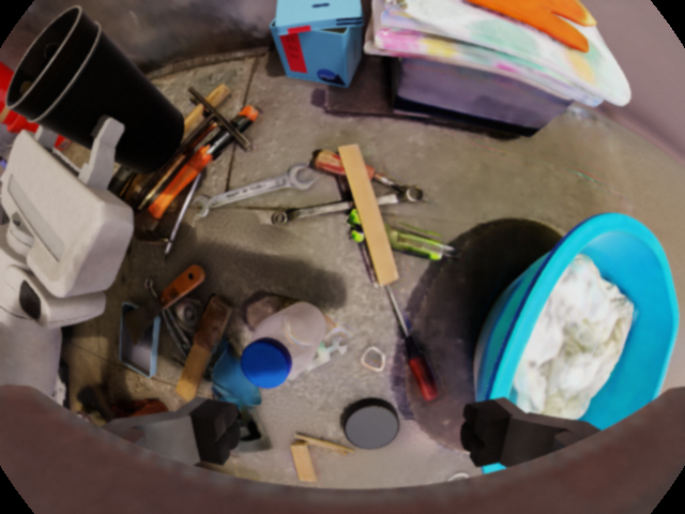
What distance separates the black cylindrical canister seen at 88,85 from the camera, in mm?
95
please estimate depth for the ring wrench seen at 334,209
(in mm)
373
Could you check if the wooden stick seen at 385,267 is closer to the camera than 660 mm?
yes
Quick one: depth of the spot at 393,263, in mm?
365
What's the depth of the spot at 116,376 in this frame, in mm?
387
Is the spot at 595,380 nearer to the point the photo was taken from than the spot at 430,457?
yes
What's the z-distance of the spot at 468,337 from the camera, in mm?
365
